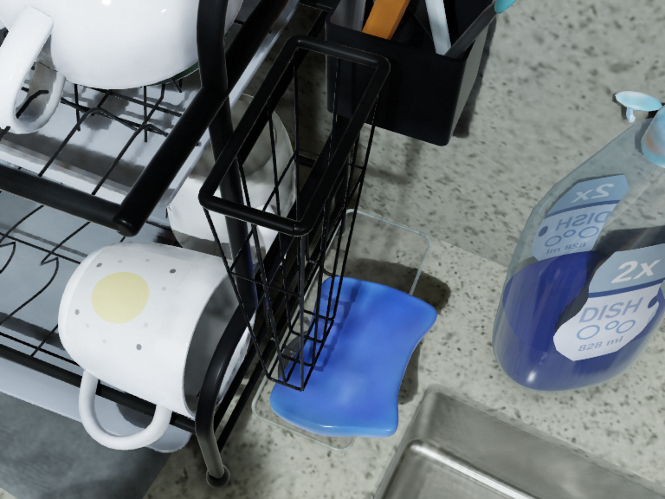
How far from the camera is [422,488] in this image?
0.756m

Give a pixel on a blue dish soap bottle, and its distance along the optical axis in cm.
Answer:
[595,277], 50.6 cm

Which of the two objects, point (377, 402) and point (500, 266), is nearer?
point (377, 402)

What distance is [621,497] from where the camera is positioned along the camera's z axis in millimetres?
665

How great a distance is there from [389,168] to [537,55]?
0.613 feet

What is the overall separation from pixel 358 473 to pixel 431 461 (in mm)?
181

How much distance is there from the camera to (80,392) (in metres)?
0.529

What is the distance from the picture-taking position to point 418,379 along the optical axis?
0.648 m

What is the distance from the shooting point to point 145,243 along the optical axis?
21.29 inches

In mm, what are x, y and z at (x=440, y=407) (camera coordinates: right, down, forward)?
(91, 133, 697)

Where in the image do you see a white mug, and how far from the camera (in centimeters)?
(141, 312), 49.5 centimeters

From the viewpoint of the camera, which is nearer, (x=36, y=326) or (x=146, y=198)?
(x=146, y=198)

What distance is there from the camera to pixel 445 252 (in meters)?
0.713

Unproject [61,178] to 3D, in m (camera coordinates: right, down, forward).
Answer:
(-0.135, -0.035, 0.412)

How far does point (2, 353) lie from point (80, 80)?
26.9 cm

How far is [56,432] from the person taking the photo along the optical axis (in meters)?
0.620

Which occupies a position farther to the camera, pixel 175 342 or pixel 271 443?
pixel 271 443

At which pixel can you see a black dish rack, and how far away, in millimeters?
(122, 182), 419 millimeters

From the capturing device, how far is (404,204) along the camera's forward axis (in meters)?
0.704

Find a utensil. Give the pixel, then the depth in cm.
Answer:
(475,30), 41.1 cm

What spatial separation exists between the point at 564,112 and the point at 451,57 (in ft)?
0.474
